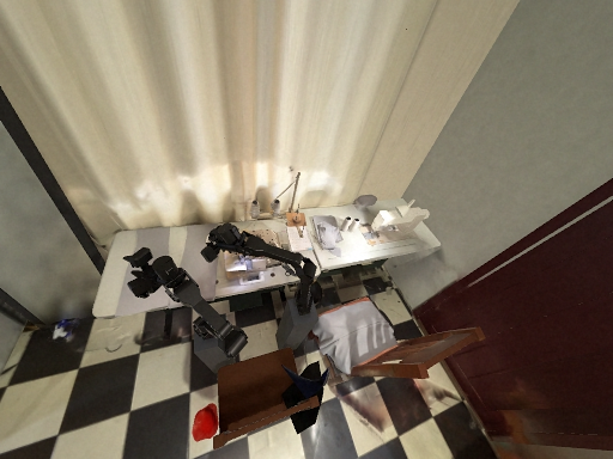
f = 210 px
(1) Estimate depth: the wooden chair @ column 414, row 360.
Solution: 825 millimeters.
(2) distance the wooden chair @ column 414, row 360 and the surface at column 156, row 245
Solution: 1400 millimeters.
(3) From this vantage point, how far off is the surface at column 156, row 245?
Solution: 1199 millimeters.
(4) When you look at this photo, can you tell me which of the two, the surface at column 252, row 418 or the surface at column 356, row 340, is positioned farther away from the camera that took it?
Solution: The surface at column 356, row 340.
(5) Find which of the surface at column 68, row 227 and the surface at column 316, row 299 lies farther from the camera.
Solution: The surface at column 316, row 299.
